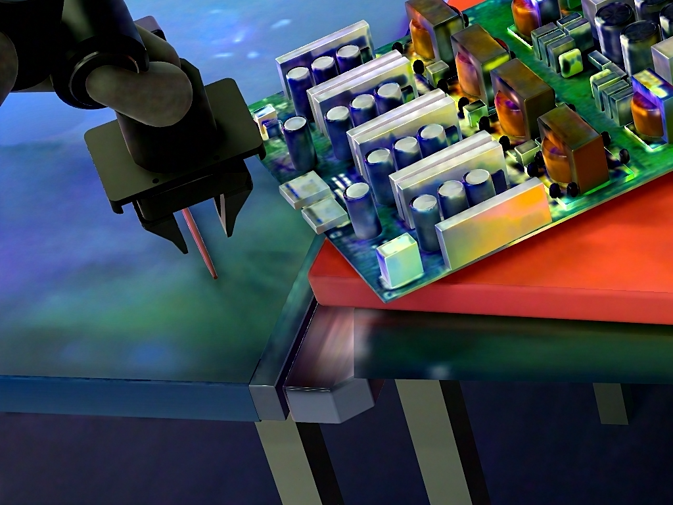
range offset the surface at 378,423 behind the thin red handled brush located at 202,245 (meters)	1.0
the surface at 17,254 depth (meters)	1.5
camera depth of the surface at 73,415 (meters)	2.5
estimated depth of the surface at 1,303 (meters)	1.4
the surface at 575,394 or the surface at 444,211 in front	surface at 444,211
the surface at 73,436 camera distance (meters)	2.5
